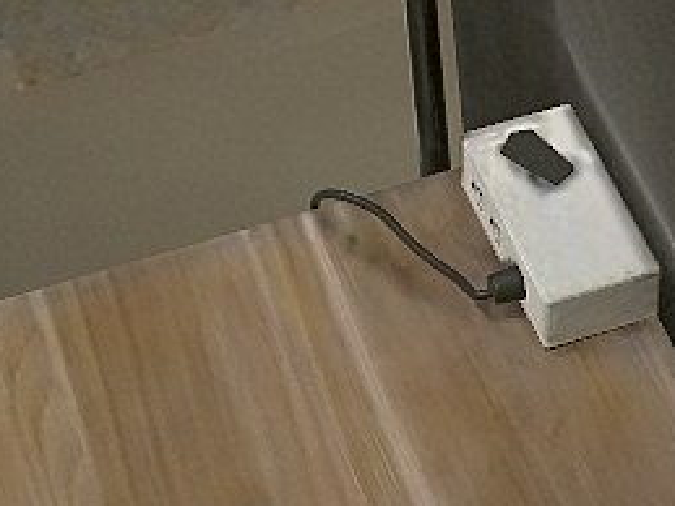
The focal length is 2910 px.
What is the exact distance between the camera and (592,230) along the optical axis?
1693mm

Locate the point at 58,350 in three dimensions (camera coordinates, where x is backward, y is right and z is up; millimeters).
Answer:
(-1721, -165, -58)

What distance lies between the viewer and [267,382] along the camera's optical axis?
169.7 centimetres

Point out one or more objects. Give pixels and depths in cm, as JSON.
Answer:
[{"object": "white box", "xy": [540, 163], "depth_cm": 172.4}]

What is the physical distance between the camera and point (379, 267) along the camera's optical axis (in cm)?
174.6

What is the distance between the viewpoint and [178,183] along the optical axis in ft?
9.71

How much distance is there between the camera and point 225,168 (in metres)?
2.97

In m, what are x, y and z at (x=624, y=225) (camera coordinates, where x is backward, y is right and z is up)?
(-1.694, 0.166, 0.016)

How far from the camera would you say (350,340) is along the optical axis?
171.2cm

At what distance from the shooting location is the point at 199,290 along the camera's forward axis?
68.65 inches

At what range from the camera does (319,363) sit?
1703mm
